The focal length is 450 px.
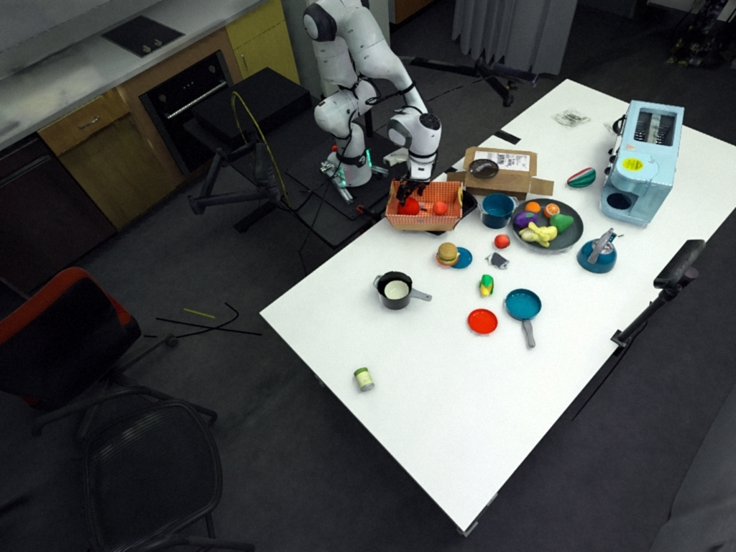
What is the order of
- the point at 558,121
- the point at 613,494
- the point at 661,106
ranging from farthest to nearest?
the point at 558,121 → the point at 613,494 → the point at 661,106

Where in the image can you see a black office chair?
(107, 451)

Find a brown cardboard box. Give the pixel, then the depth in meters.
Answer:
(514, 178), 1.657 meters

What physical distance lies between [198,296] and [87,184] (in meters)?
0.895

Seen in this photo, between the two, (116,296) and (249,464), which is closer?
(249,464)

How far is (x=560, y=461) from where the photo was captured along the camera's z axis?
1.899 meters

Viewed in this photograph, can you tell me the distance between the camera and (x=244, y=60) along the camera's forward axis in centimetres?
289.5

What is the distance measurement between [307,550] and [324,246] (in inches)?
62.04

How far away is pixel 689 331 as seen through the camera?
2180 mm

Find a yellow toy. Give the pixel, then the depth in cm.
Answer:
(528, 233), 158.1 cm

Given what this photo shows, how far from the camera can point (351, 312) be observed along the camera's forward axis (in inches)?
60.15

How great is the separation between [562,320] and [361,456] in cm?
107.7

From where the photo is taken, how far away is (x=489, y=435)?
1253mm

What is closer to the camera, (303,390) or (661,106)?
(661,106)

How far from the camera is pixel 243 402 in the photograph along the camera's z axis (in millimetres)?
2183

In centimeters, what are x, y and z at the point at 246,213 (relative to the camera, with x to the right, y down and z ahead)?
(-79.9, -41.2, 294.0)

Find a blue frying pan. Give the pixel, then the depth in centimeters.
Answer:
(525, 310), 146.7 centimeters

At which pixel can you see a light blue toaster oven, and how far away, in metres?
(649, 136), 1.626 metres

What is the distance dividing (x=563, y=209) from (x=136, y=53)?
2429mm

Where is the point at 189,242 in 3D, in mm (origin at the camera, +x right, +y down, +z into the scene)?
(-1129, -211, 2835)

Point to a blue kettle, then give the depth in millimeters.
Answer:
(599, 265), 1497 millimeters

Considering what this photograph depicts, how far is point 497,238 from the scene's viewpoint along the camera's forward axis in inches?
63.04

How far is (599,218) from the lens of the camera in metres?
1.664
